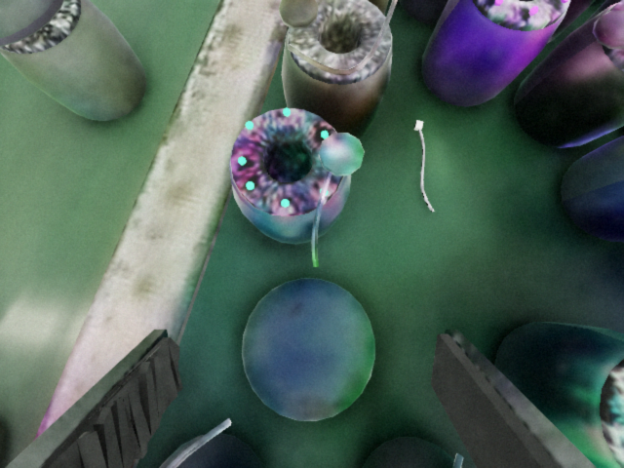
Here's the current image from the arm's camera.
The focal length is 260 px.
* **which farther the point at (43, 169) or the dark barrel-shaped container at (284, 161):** The point at (43, 169).
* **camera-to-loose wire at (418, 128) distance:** 14.6 cm.
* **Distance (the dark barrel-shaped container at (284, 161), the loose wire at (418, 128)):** 8.9 cm.
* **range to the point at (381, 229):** 13.8 cm.
